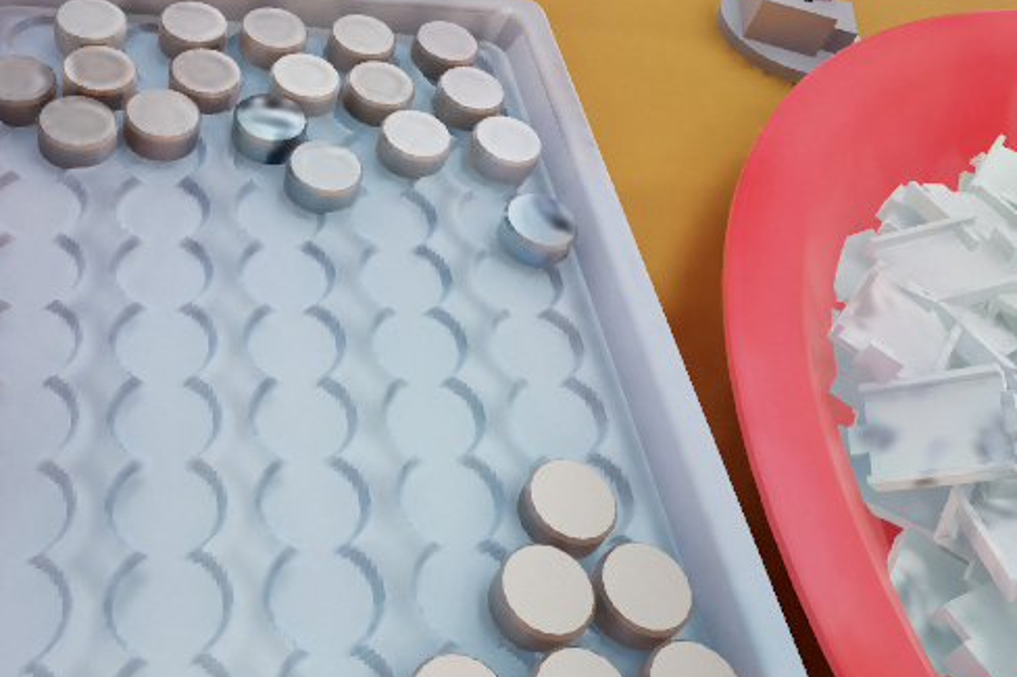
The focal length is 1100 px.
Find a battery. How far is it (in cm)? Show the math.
Position in the image: (532, 234)
Edges: (502, 213), (570, 247)
Apparent size = √((570 − 502)² + (247 − 213)²) = 76 px
True size ≈ 1.1 cm
Distance = focal length × true size / apparent size = 1100 × 1.1 / 76 = 15.9 cm
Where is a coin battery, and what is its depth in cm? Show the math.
Position in the image: (559, 605)
Edges: (498, 567), (583, 631)
Apparent size = √((583 − 498)² + (631 − 567)²) = 106 px
True size ≈ 1.1 cm
Distance = focal length × true size / apparent size = 1100 × 1.1 / 106 = 11.4 cm
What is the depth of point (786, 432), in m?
0.139
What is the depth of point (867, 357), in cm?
14.7
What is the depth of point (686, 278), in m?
0.187
